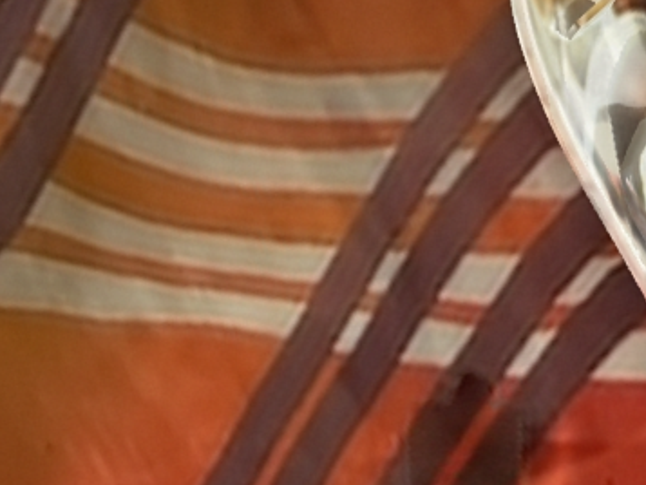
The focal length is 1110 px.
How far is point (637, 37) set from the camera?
0.556 feet

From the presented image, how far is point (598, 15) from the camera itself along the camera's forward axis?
0.529 ft

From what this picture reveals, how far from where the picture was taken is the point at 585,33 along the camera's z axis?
165 mm

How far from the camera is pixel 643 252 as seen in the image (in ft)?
0.52

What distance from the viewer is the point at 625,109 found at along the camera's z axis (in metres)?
0.17

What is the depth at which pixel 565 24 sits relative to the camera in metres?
0.16

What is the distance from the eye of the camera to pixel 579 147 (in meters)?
0.16

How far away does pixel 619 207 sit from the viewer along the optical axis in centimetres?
15.9

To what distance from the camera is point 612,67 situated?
0.17 metres
